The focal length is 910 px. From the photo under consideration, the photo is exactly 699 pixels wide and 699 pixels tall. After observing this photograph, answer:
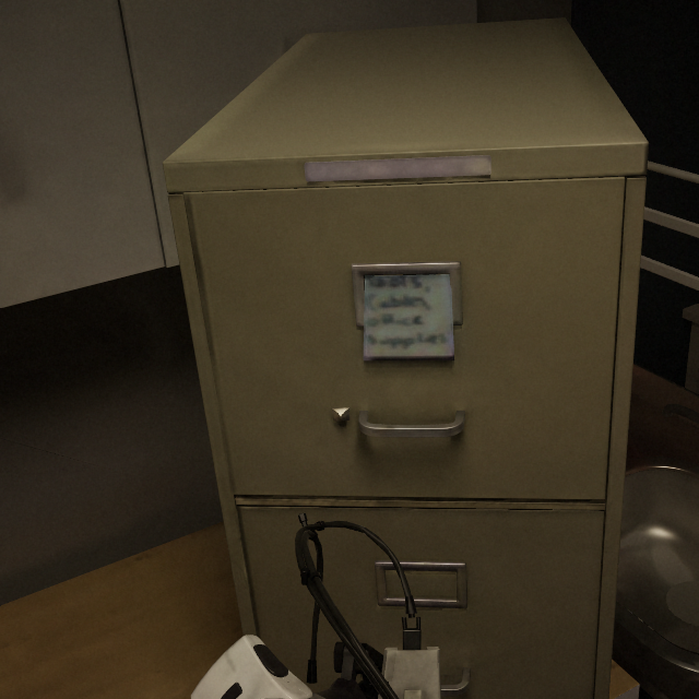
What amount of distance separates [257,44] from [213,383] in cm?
71.8

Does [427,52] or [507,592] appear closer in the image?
[507,592]

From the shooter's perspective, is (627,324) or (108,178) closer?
(627,324)

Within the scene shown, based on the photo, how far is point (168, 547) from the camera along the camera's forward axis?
1523 millimetres

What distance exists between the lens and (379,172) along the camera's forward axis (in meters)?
0.713

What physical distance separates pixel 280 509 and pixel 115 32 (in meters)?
0.736

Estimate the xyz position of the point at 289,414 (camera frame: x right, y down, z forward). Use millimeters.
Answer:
(-54, 59, 828)

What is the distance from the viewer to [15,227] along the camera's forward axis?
1267 mm

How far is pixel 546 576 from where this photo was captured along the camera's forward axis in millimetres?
880

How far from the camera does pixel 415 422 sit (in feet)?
2.675

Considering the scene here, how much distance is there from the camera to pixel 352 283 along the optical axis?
0.761m

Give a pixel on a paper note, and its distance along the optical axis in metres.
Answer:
(395,305), 0.760 metres

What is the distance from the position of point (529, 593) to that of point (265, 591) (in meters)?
0.267

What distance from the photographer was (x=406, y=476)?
844mm

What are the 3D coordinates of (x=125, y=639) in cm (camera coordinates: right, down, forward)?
(-33.2, 42.9, 133.9)

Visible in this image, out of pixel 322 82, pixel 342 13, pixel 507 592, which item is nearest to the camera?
pixel 507 592

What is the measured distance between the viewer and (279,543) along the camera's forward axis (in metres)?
0.903

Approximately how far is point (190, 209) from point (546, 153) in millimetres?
290
